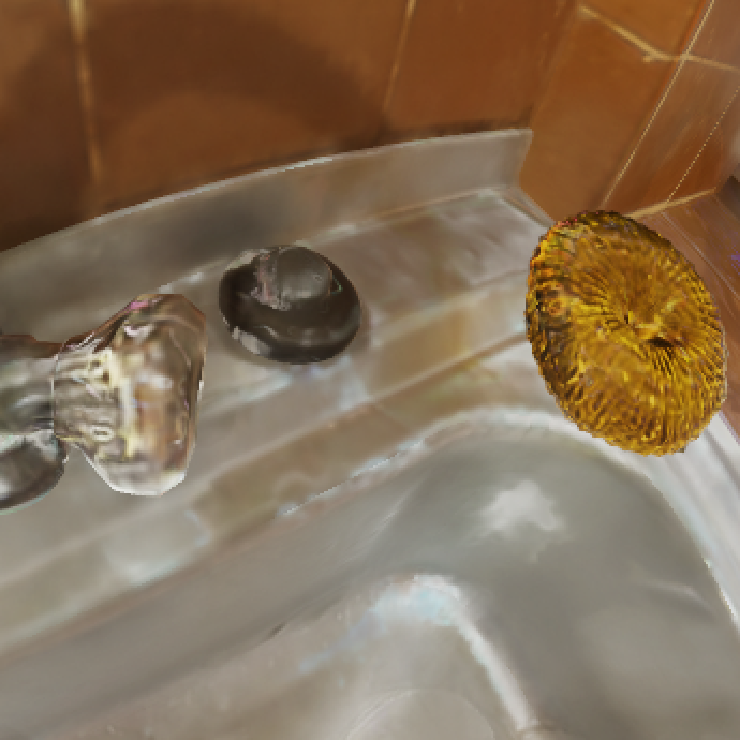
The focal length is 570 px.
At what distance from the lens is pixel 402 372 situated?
0.192m

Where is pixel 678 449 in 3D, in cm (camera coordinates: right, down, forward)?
(11.7, 2.4, 19.2)

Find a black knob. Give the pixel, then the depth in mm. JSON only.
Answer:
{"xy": [299, 299], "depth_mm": 165}

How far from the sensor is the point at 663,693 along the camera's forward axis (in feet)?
0.691

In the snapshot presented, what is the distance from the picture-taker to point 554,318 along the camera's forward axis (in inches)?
7.22

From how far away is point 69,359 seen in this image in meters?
0.096

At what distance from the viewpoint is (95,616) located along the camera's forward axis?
125 mm

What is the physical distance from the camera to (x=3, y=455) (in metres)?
0.115

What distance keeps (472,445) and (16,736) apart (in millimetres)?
225

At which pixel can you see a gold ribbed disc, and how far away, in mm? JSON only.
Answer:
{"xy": [601, 335], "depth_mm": 181}

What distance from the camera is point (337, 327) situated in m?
0.173

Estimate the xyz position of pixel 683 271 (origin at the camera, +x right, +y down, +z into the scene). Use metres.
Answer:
(0.122, -0.041, 0.199)

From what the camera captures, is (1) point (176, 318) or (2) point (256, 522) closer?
(1) point (176, 318)

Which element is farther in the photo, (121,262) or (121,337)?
(121,262)

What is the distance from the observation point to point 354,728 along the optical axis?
0.250 meters

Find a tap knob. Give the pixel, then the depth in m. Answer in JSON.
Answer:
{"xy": [151, 382], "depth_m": 0.092}

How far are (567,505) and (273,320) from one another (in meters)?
0.147

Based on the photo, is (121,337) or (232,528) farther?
(232,528)

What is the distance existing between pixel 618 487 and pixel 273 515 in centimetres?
13.9

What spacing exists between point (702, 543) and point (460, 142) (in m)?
0.181
